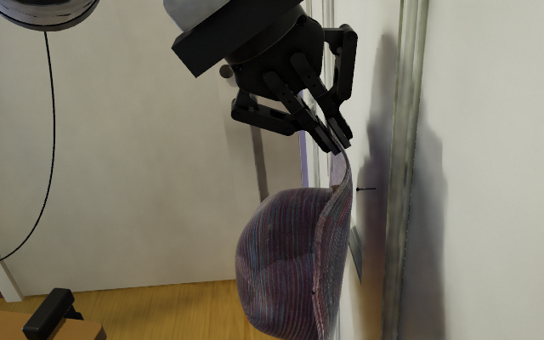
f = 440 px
Estimate the extra distance from the camera to the spot at (203, 297) compared with the purple hat at pixel (280, 261). In m, please.
1.40 m
Estimate the extra distance from the camera to the spot at (199, 257) compared with the spot at (164, 152). In m, please.
0.27 m
Estimate the extra distance from the camera to the spot at (103, 277) compared with the spot at (165, 174). In m, please.
0.27 m
Estimate the extra distance from the camera to the spot at (362, 111) compared with the spot at (294, 57). In m, please.
0.20 m
How far do you reckon the purple hat at pixel (280, 261) is from the spot at (362, 111)? In m, please.
0.23 m
How far from the spot at (164, 152) is the spot at (165, 174)? In m, please.
0.09 m
